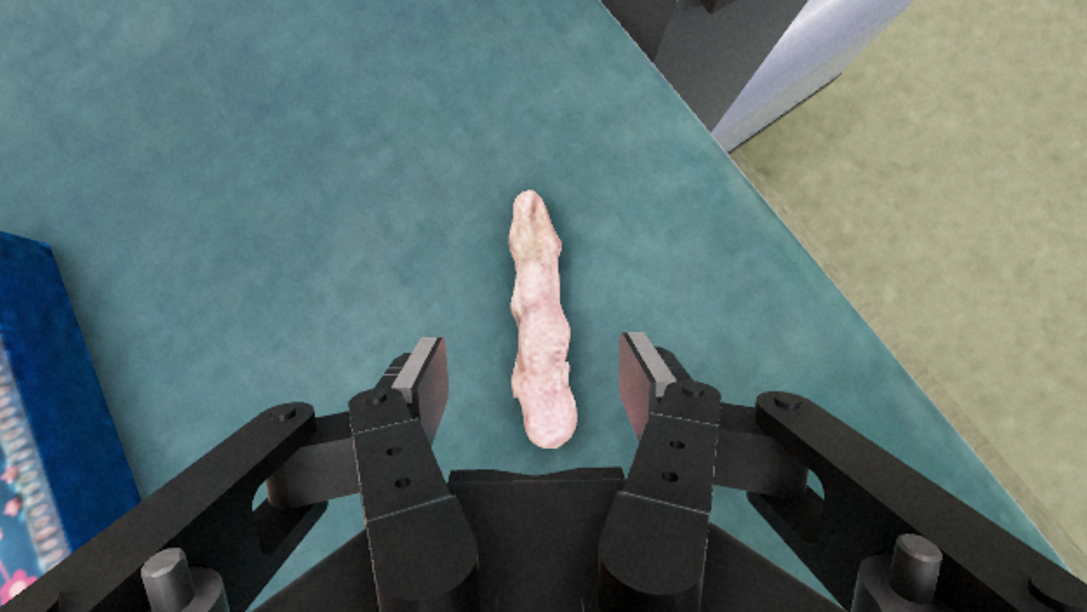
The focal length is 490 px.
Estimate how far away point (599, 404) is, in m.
0.208
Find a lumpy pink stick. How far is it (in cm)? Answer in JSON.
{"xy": [534, 279], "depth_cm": 19.8}
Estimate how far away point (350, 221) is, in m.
0.225
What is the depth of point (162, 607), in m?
0.067
